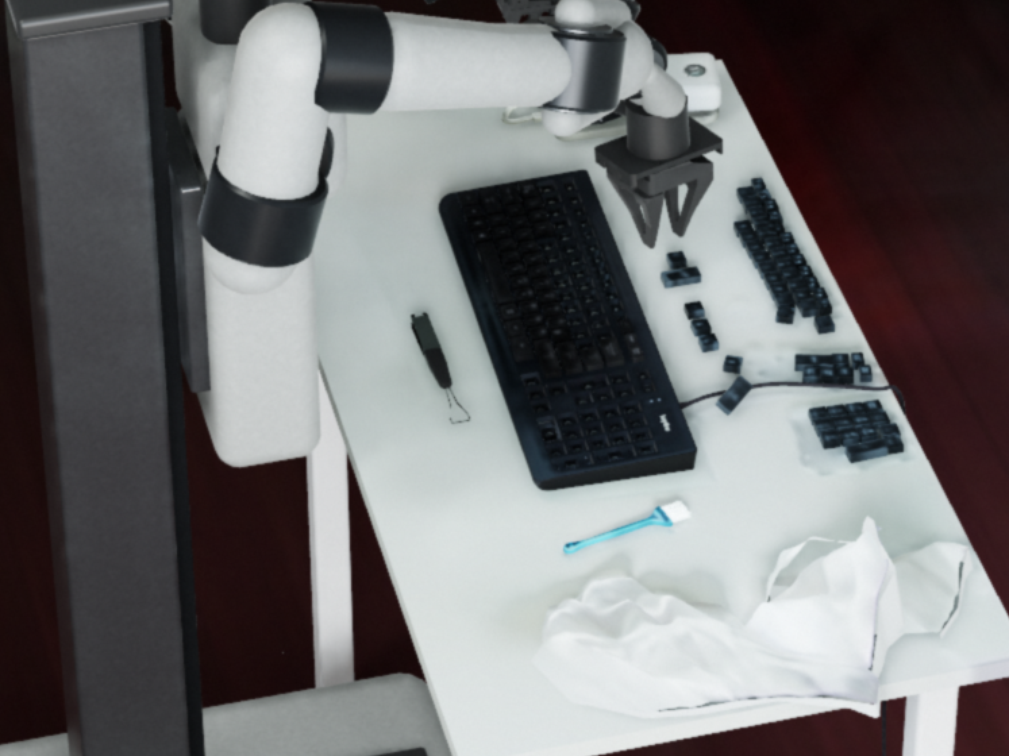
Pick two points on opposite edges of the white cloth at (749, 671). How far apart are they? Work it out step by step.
True size ≈ 29.3 cm
Edges: (543, 627), (880, 700)
Size in pixels = √((880 - 543)² + (700 - 627)²) = 345 px
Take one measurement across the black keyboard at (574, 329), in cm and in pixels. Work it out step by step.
True size ≈ 14.9 cm
Edges: (490, 359), (641, 306)
Size in pixels = √((641 - 490)² + (359 - 306)²) = 160 px
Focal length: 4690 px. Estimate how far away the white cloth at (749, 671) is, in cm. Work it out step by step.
Distance = focal length × true size / size in pixels = 4690 × 29.3 / 345 = 398.3 cm
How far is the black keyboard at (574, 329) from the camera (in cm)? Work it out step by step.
Distance = focal length × true size / size in pixels = 4690 × 14.9 / 160 = 436.8 cm
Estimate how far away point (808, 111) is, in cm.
577.8
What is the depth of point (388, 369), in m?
4.210
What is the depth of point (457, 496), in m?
4.073
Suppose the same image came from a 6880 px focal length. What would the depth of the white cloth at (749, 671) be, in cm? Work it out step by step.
Distance = focal length × true size / size in pixels = 6880 × 29.3 / 345 = 584.3 cm
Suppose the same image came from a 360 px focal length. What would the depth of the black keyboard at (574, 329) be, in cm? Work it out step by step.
Distance = focal length × true size / size in pixels = 360 × 14.9 / 160 = 33.5 cm
